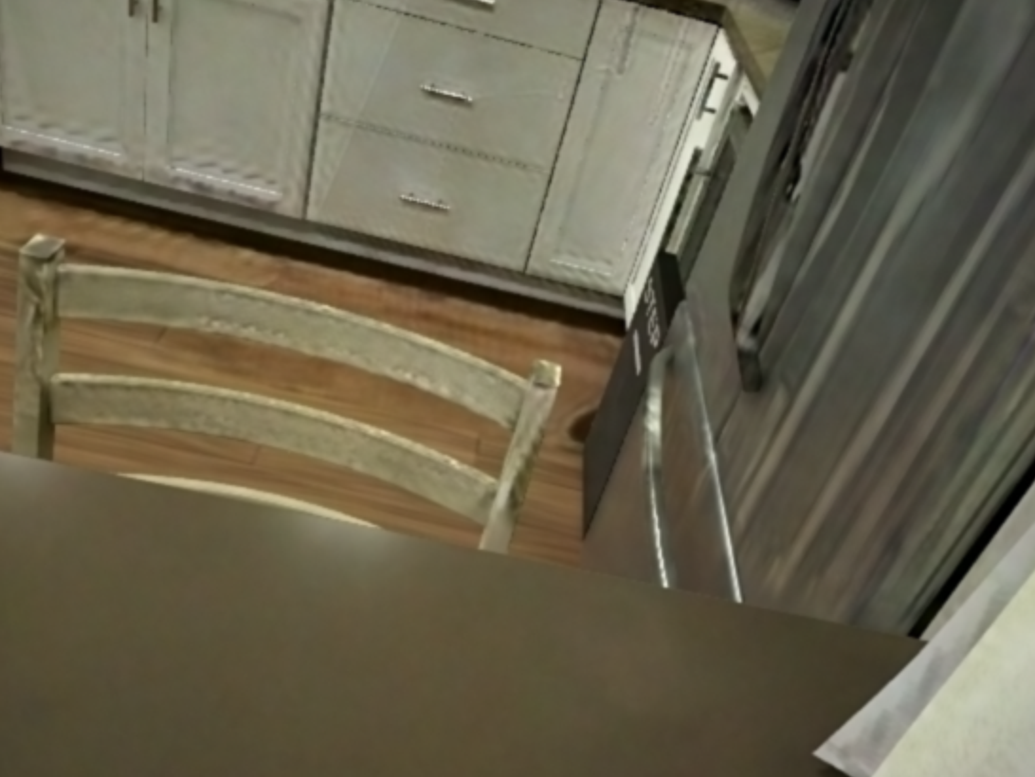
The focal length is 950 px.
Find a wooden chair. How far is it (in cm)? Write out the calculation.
Position in the image: (484, 505)
Edges: (15, 340), (532, 469)
Span in the image = sqrt((532 - 15)^2 + (469 - 340)^2) = 533 px
Real span ≈ 41.5 cm
Distance from the camera = focal length * real span / span in the image = 950 * 41.5 / 533 = 74.0 cm
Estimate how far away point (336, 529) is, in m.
0.605
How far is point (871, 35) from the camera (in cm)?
100.2
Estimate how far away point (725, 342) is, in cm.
125.2
